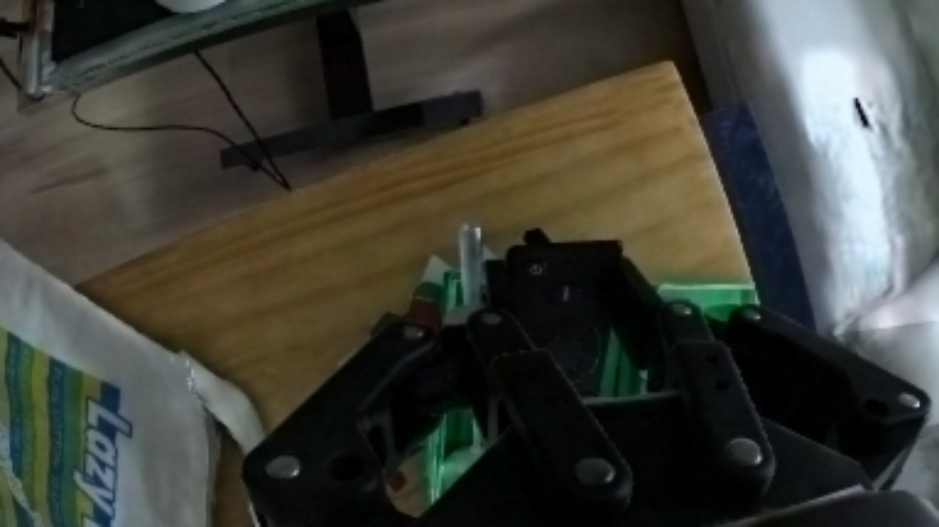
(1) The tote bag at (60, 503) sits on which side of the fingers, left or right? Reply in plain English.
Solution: Pretty sure it's left.
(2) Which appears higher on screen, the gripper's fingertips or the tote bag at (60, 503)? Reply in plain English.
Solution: The gripper's fingertips are higher in the image.
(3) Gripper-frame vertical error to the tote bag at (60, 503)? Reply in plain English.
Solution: It's 6.7 in down.
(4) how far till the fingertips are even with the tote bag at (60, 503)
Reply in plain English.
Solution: 0.3 in forward.
